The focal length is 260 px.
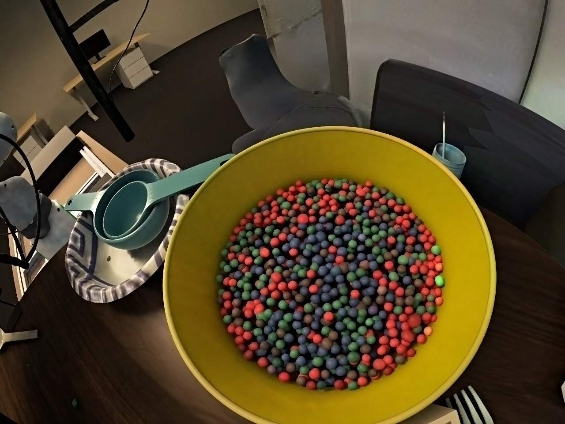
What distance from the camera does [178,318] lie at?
118mm

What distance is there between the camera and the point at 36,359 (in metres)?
0.168

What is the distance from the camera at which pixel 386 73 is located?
0.938 metres

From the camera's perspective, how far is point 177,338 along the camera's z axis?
107 mm

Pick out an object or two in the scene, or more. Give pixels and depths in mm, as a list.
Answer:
- small multicolored balls [334, 314]: 138 mm

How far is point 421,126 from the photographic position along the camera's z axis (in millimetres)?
959

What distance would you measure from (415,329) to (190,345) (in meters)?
0.116

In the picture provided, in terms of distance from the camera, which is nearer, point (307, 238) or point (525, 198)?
point (307, 238)

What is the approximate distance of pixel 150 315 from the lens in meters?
0.186

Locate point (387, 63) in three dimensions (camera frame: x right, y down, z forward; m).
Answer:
(0.447, -0.631, 0.933)

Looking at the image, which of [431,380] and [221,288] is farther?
[221,288]

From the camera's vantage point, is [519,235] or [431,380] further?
[519,235]

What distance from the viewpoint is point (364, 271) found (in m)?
0.143

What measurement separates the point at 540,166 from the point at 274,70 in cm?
150.5

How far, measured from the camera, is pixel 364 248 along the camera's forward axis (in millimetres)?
152

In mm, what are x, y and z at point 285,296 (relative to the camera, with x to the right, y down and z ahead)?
(2, 47, 143)

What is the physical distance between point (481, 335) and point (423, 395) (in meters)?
0.036

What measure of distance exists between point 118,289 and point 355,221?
176 millimetres
